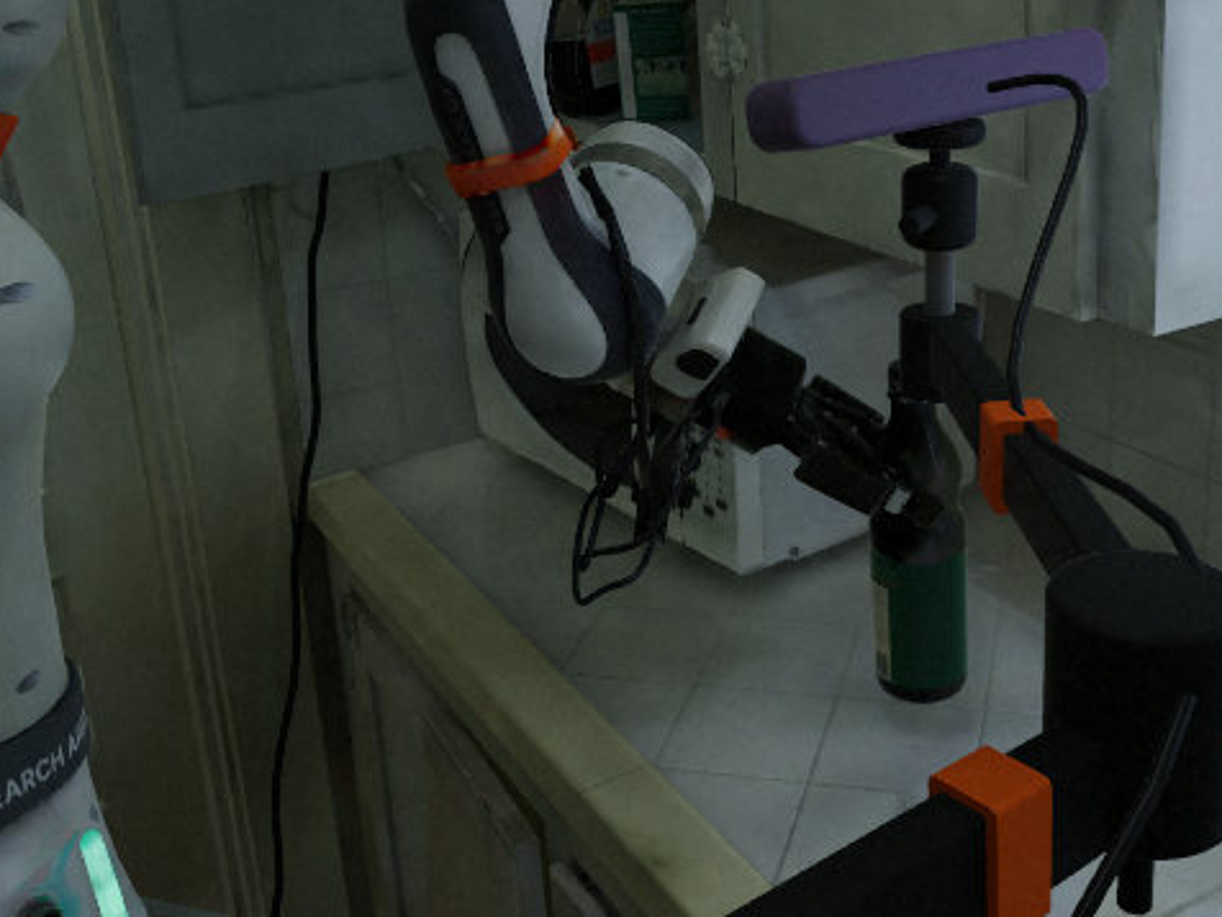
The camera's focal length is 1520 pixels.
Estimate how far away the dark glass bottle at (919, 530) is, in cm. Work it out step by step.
Physical span ≈ 6.5 cm
Opposite edges: (868, 533), (965, 529)
Span in the image = √((965 − 868)² + (533 − 529)²) = 97 px
Depth = focal length × physical span / span in the image = 1520 × 6.5 / 97 = 101.9 cm
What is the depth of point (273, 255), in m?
1.477
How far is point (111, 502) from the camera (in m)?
1.595
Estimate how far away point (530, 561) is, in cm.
136.5
